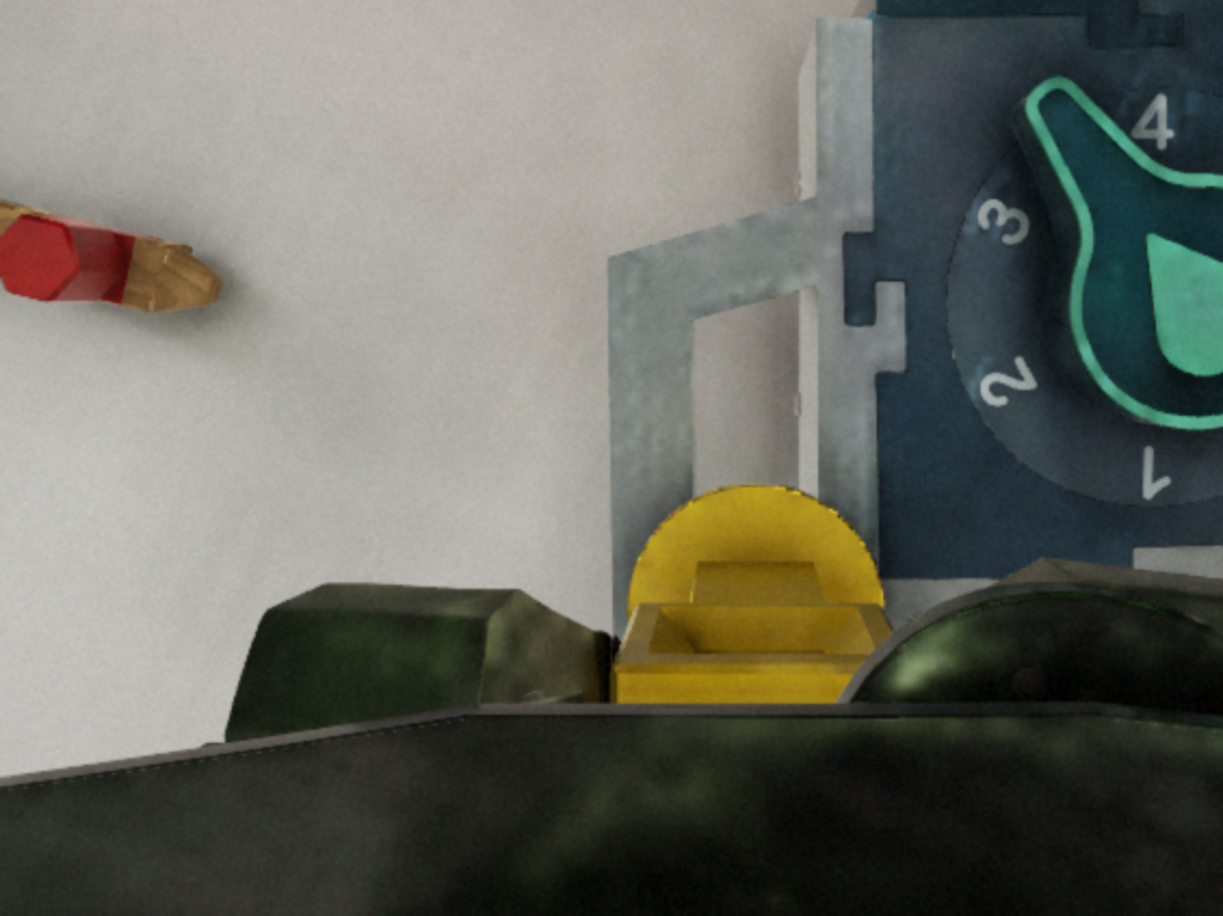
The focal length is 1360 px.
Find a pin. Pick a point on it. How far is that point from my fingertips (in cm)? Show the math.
Where the fingertips would meet: at (759, 680), depth ~ 19.0 cm
Pin: at (24, 254), depth ~ 28.3 cm
Ahead = object depth - fingertip depth = 28.3 - 19.0 = 9.3 cm
Right of the fingertips ~ -15.1 cm
Down from the fingertips ~ -6.9 cm
Straight-line distance = sqrt(ahead**2 + right**2 + down**2) = sqrt(9.3**2 + (-15.1)**2 + (-6.9)**2) = 19.0 cm
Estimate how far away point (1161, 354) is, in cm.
22.3
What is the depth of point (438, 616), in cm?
11.8
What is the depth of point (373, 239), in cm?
33.0
